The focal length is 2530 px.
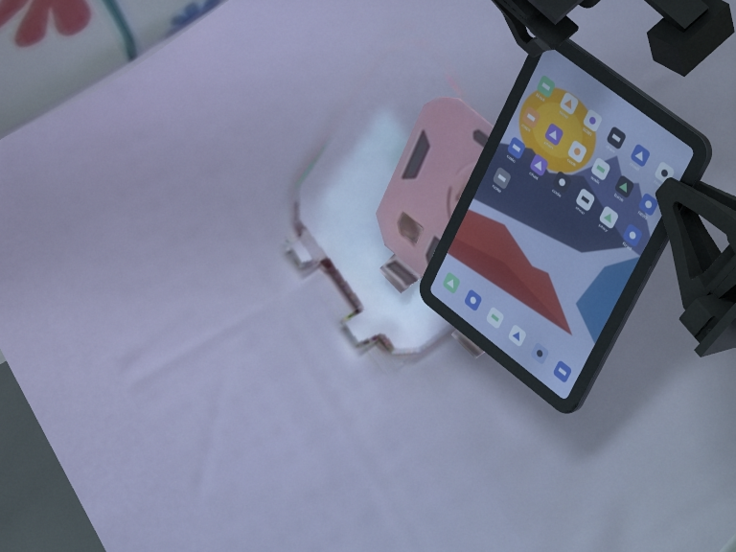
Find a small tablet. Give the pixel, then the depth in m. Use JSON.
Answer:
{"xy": [590, 133], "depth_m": 1.529}

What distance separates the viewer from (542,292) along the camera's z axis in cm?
156.6

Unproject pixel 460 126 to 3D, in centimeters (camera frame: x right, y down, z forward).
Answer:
(6.0, -9.8, 165.0)

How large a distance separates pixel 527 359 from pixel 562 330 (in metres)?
0.034

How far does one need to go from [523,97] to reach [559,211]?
7.4 centimetres

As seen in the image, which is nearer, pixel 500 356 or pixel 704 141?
pixel 704 141

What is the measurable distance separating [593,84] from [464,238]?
0.140 m

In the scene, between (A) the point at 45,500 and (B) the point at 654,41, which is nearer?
(B) the point at 654,41

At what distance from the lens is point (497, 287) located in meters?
1.587

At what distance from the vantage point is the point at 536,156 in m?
1.556

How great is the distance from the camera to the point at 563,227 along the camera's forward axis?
1550 millimetres

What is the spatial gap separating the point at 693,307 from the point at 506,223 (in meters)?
0.169

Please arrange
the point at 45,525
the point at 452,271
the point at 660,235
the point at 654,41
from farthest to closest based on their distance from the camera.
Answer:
the point at 45,525 > the point at 452,271 > the point at 660,235 > the point at 654,41

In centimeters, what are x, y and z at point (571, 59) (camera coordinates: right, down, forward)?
(12.3, -13.1, 153.1)

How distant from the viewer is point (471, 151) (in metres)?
1.648

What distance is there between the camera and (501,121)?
5.146 feet

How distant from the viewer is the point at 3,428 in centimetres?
255.6

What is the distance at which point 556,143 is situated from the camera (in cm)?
154.5
